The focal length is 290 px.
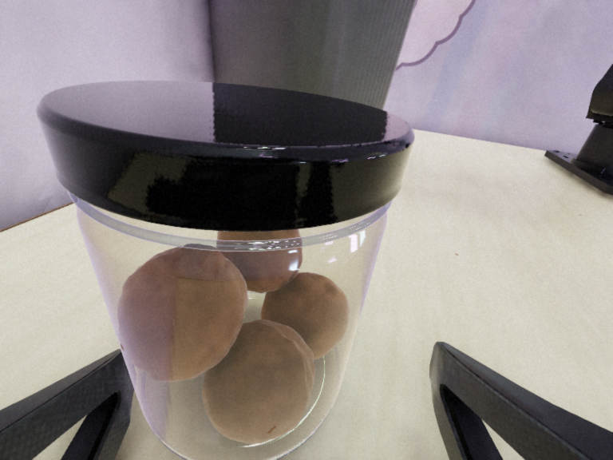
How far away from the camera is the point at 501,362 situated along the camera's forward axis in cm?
13.9

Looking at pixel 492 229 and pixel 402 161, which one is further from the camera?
pixel 492 229

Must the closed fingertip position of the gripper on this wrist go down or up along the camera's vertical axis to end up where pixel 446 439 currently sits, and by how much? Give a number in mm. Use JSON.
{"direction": "down", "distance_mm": 17}

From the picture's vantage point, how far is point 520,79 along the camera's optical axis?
575mm

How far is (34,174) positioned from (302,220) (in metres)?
0.238

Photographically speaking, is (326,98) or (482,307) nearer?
(326,98)

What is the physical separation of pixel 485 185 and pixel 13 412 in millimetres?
426

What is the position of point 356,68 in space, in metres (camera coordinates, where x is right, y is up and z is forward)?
(0.051, 0.165, 0.297)

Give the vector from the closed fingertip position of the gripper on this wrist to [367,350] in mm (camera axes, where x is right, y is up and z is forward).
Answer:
(36, -14, 43)

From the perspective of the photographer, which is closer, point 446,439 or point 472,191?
point 446,439

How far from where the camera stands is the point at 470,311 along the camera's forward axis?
167mm

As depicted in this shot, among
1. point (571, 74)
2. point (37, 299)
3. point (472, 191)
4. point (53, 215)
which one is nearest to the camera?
point (37, 299)

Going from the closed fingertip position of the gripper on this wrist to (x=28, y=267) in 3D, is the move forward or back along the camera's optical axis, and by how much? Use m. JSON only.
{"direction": "forward", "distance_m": 0.066}

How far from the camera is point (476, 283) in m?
0.190

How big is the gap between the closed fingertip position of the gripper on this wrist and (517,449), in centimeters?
6.1

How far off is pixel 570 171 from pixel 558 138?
18.9 cm

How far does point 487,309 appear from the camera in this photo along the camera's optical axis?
170 millimetres

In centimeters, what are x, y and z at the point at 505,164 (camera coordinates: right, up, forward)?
(31.6, 10.3, 46.3)

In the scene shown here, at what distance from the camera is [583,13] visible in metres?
0.509

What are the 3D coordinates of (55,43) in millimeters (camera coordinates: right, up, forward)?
(-162, 120, 188)

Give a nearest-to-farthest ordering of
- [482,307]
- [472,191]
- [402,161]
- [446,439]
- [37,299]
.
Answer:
[402,161] < [446,439] < [37,299] < [482,307] < [472,191]

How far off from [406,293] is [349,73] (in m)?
0.228

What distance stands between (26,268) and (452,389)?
0.210 metres

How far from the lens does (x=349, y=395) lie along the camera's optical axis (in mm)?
117

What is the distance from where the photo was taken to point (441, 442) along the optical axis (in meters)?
0.106

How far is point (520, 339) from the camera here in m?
0.153

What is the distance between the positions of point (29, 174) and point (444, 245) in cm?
29.7
